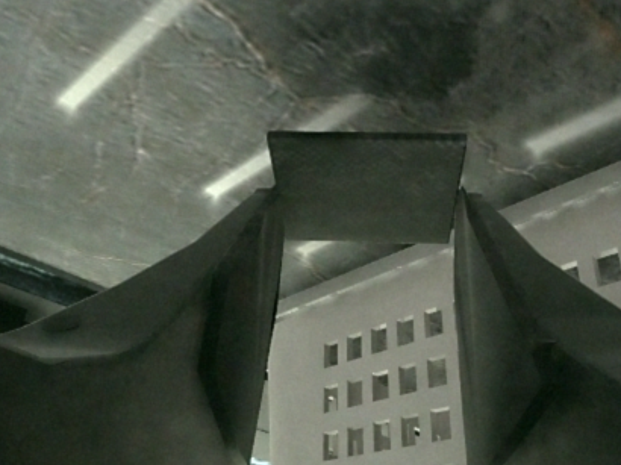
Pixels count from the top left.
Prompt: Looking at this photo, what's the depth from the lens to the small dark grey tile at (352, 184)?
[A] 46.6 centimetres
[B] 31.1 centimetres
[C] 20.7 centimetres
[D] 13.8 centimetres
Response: [D]

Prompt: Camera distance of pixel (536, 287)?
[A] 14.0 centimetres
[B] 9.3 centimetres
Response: [B]

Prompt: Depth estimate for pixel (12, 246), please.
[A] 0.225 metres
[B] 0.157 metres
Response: [A]

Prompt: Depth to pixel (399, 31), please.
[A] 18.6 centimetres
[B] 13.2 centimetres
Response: [B]

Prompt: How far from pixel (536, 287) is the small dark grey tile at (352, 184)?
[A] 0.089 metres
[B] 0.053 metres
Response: [B]

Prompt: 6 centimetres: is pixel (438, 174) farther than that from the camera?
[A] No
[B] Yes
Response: [B]

